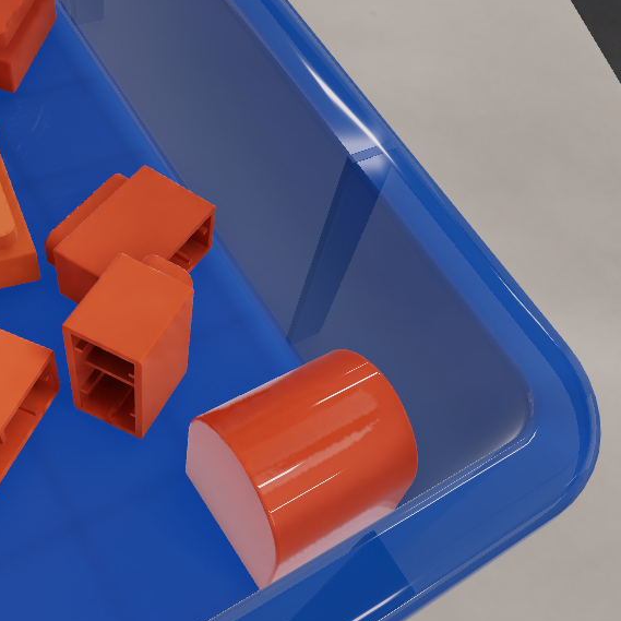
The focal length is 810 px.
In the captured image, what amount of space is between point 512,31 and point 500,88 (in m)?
0.031

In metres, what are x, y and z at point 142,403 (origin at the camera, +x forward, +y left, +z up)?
(0.155, 0.032, -0.018)

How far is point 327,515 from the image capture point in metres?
0.138

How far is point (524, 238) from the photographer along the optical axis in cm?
22.5

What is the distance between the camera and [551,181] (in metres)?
0.240

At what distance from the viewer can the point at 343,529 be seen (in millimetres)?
148

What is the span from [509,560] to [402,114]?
0.135 m

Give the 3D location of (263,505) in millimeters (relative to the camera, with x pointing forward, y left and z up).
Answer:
(131, 8, -32)

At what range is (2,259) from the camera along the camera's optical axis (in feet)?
0.577

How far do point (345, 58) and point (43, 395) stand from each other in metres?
0.142

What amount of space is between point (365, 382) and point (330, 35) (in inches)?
5.88

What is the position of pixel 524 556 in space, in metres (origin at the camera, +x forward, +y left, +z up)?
(0.172, -0.047, -0.054)

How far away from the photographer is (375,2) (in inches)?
10.70

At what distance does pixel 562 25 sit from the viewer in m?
0.285

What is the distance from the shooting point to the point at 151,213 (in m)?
0.182

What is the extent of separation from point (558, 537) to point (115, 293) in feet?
0.357

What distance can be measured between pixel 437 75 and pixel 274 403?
0.504 ft

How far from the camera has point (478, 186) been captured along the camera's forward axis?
23.4 cm
